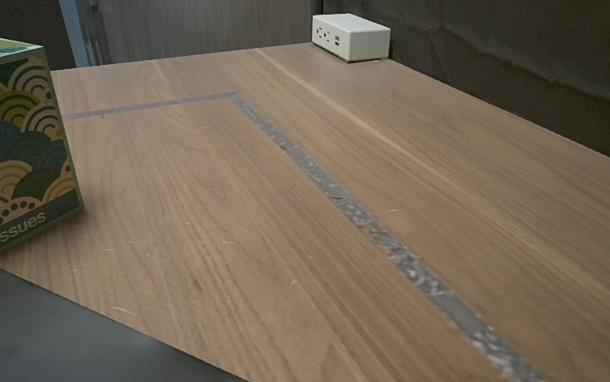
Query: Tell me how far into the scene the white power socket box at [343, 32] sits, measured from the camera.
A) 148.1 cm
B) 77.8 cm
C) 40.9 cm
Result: B)
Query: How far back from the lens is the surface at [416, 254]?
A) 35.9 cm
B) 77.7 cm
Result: A)
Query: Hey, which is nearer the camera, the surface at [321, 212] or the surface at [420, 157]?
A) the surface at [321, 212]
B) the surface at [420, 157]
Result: A)
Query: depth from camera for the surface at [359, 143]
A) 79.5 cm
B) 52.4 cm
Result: B)
